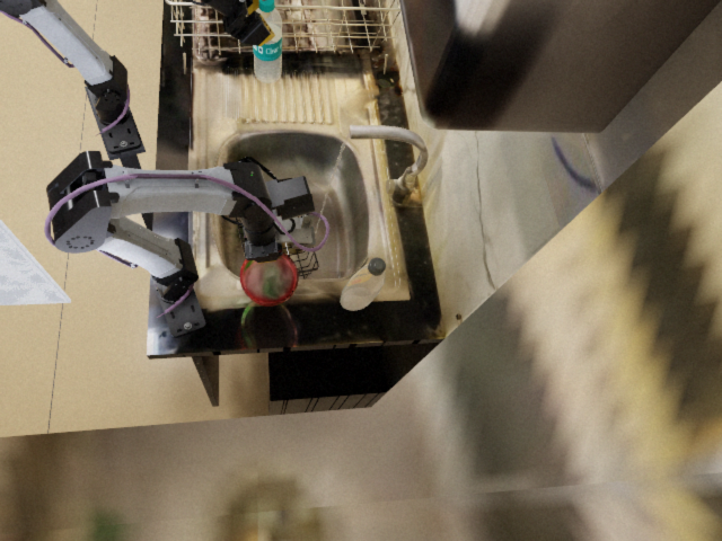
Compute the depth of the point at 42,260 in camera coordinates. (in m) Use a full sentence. The range from the camera to the point at 42,260 is 1.97 meters.
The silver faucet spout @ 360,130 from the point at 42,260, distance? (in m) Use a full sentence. A string stretched from the silver faucet spout @ 360,130 to the point at 42,260 would measure 1.48 meters.
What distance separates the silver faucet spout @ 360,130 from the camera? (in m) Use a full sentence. The photo places the silver faucet spout @ 360,130 at a depth of 1.07 meters.
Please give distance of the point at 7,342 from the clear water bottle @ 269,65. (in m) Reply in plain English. Straight-line distance, the point at 7,342 to the clear water bottle @ 269,65: 1.38 meters.
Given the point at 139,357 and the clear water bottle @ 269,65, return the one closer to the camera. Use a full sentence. Of the clear water bottle @ 269,65 and the point at 139,357, the one nearer the lens is the clear water bottle @ 269,65.
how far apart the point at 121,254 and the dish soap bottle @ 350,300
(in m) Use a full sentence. From the point at 121,254 to the dish soap bottle @ 350,300 it is 0.44 meters.
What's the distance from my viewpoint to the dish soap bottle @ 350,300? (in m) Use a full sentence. The range from the camera to the dish soap bottle @ 350,300 is 1.11 meters.
